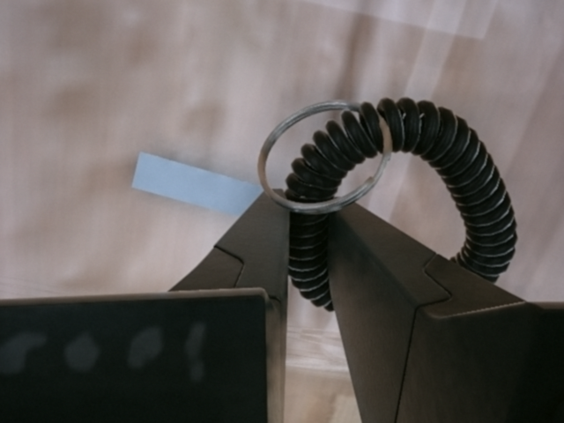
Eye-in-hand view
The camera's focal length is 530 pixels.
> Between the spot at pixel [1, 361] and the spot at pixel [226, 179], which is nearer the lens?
spot at pixel [1, 361]
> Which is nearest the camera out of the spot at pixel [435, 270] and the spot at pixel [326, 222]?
spot at pixel [435, 270]
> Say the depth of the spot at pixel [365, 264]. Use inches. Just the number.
3.3
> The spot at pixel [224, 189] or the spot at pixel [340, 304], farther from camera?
spot at pixel [224, 189]
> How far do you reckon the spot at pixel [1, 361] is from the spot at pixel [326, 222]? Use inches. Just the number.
2.9
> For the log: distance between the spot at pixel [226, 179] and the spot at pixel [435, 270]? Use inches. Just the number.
2.8
